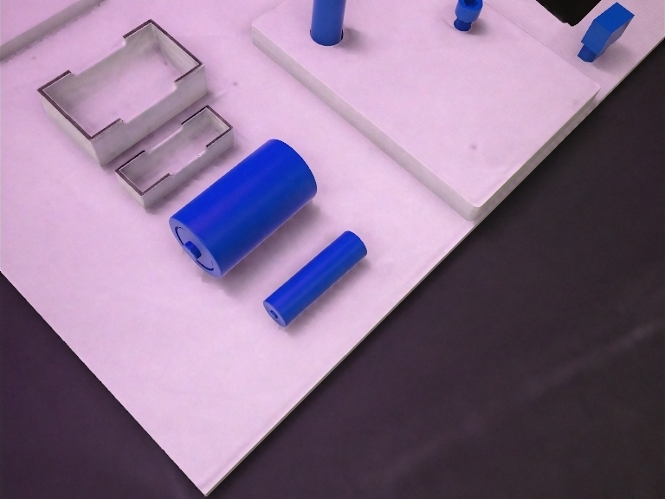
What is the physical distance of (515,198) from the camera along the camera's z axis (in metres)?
0.334

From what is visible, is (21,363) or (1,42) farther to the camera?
(1,42)

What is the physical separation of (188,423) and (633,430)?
186mm

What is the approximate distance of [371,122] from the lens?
1.054ft

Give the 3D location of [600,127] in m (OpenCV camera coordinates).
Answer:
(0.143, -0.065, 0.359)

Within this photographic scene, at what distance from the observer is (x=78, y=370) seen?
0.276m

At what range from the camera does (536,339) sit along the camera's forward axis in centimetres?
30.1

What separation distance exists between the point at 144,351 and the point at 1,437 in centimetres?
6.2

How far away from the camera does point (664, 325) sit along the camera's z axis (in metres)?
0.310

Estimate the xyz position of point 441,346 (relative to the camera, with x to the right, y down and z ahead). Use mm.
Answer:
(48, 43, 295)

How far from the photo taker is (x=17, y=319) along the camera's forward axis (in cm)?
28.3

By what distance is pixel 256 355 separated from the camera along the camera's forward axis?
279mm

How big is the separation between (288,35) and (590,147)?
6.59 inches

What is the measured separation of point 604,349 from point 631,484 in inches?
2.27

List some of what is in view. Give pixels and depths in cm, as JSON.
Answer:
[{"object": "blue peg", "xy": [325, 11], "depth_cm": 32.1}, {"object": "small blue fastener", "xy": [468, 14], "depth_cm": 34.2}, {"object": "thin blue rod", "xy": [277, 305], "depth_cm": 27.4}, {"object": "large blue cylinder", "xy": [260, 192], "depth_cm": 27.7}]

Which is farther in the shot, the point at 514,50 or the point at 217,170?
the point at 514,50

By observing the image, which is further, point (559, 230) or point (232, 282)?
point (559, 230)

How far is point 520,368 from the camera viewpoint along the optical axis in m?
0.294
